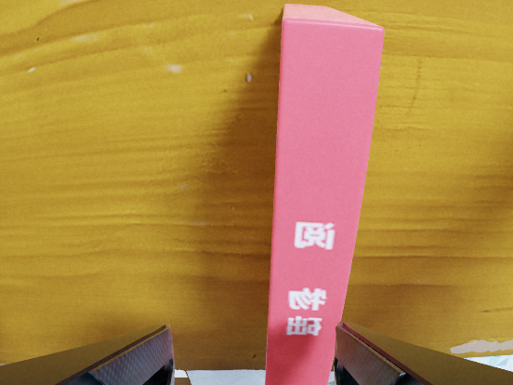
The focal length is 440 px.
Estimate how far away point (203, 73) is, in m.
0.25
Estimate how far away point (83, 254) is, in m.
0.33
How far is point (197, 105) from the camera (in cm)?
25.9
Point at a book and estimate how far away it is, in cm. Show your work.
Location: (306, 227)
Endpoints: (272, 223), (357, 227)
Span in pixels = sqrt((357 - 272)^2 + (227 - 223)^2) = 85 px
Real span: about 2.4 cm
Distance = focal length * real span / span in pixels = 440 * 2.4 / 85 = 12.4 cm
